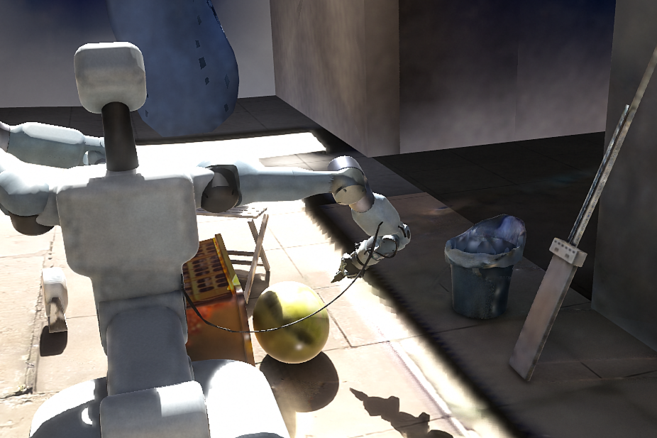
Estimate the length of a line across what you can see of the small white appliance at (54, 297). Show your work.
Physical span ≈ 22.2 cm
Edges: (52, 267), (58, 331)
Apparent span = sqrt((58 - 52)^2 + (331 - 267)^2) = 64 px
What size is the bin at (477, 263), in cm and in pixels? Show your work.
Physical span ≈ 38.7 cm
Edges: (470, 317), (490, 218)
Apparent span = sqrt((490 - 470)^2 + (317 - 218)^2) = 101 px
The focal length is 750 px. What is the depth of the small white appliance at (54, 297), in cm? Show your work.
Distance = focal length * physical span / apparent span = 750 * 22.2 / 64 = 260.2 cm
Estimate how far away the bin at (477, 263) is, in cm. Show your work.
Distance = focal length * physical span / apparent span = 750 * 38.7 / 101 = 287.4 cm
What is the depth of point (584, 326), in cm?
265.4
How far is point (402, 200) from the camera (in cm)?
411.3
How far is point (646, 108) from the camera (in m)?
2.365
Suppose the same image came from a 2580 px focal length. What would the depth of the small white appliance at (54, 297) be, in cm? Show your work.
Distance = focal length * physical span / apparent span = 2580 * 22.2 / 64 = 894.9 cm
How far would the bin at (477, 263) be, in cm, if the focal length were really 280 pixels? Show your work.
Distance = focal length * physical span / apparent span = 280 * 38.7 / 101 = 107.3 cm
